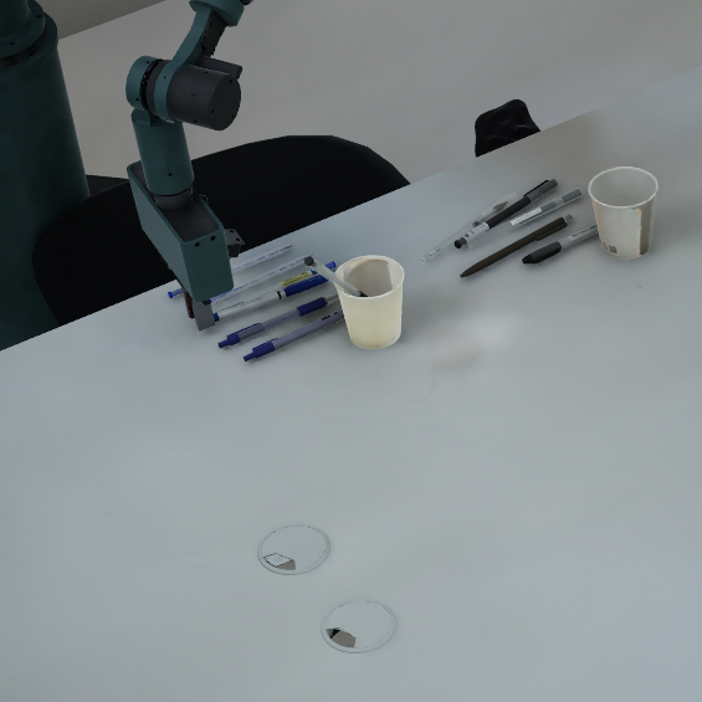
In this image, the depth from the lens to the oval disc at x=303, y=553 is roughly 9.6 ft.
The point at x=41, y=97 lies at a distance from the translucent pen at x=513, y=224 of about 2.4 ft.
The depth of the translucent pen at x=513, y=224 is 10.7 ft.
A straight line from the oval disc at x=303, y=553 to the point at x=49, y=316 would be 3.6 ft long.
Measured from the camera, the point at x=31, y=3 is 12.4 ft away.
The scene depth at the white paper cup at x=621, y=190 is 10.6 ft.
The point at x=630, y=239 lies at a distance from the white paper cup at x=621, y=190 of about 0.2 ft.
